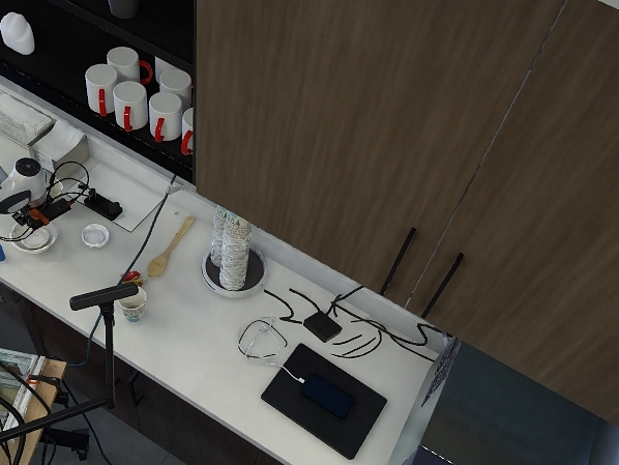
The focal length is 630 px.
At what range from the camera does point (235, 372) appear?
1966 mm

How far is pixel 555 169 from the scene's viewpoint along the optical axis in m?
1.045

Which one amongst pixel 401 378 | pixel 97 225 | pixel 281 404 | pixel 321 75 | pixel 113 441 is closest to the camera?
pixel 321 75

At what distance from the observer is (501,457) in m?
1.483

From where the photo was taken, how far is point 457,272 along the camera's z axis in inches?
52.11

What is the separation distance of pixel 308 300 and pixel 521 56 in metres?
1.325

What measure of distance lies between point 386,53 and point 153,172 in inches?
55.14

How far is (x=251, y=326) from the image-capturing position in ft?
6.799

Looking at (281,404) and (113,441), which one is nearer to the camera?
(281,404)

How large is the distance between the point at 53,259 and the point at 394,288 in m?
1.245

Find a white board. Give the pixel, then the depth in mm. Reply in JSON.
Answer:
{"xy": [111, 179], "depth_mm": 2340}

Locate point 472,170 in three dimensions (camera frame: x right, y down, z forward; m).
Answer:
(0.286, -0.109, 1.128)

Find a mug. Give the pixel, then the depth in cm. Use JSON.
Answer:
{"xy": [164, 131], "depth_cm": 159.5}

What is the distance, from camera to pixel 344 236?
1.426 meters

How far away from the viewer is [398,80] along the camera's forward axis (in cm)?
107.8

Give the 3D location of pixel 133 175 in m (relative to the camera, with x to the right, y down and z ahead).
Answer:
(-0.662, -0.213, 2.338)

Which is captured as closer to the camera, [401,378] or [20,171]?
[20,171]

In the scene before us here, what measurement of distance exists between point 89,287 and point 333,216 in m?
1.050

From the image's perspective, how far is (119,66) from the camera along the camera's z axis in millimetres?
1629
